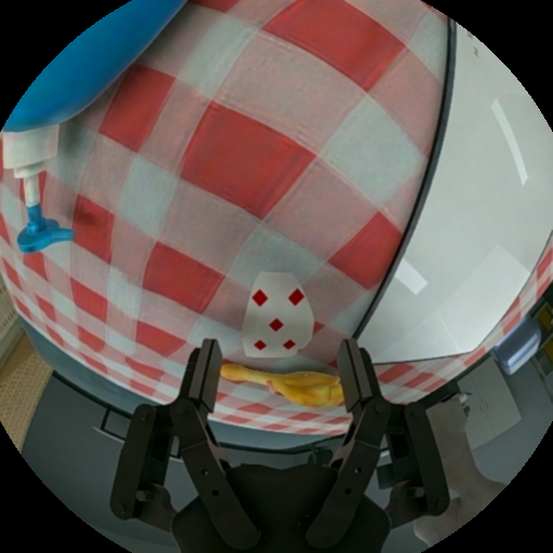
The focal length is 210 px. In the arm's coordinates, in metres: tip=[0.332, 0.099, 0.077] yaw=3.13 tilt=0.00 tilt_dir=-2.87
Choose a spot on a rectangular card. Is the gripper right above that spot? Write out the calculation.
Rectangular card: pixel (280, 301)
Where the gripper would land: (279, 311)
Offset right in the picture ~ 0.001 m
Offset up in the picture ~ 0.009 m
Picture right, in the arm's axes = (cos(yaw), sin(yaw)) = (cos(3.13), sin(3.13)) = (-1.000, 0.012)
Picture up, in the arm's axes = (-sin(yaw), cos(yaw)) = (-0.012, -1.000)
Move = offset right * picture right + offset up * picture up = 0.001 * (-1.000, 0.012) + 0.009 * (-0.012, -1.000) = (-0.001, -0.009) m
New position = tip + move = (0.332, 0.099) + (-0.001, -0.009) = (0.331, 0.090) m
Length of the move = sqrt((-0.001)**2 + (-0.009)**2) = 0.009 m
Lined up (within 0.02 m)? 0.009 < 0.02, so yes
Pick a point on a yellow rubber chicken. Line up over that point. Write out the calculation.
Yellow rubber chicken: pixel (296, 385)
Where the gripper would land: (279, 311)
Offset right in the picture ~ 0.016 m
Offset up in the picture ~ -0.071 m
Picture right, in the arm's axes = (cos(yaw), sin(yaw)) = (cos(3.13), sin(3.13)) = (-1.000, 0.012)
Picture up, in the arm's axes = (-sin(yaw), cos(yaw)) = (-0.012, -1.000)
Move = offset right * picture right + offset up * picture up = 0.016 * (-1.000, 0.012) + (-0.071) * (-0.012, -1.000) = (-0.015, 0.071) m
New position = tip + move = (0.332, 0.099) + (-0.015, 0.071) = (0.317, 0.170) m
Length of the move = sqrt((-0.015)**2 + 0.071**2) = 0.073 m
Already lined up (within 0.02 m)? 0.073 >= 0.02, so no
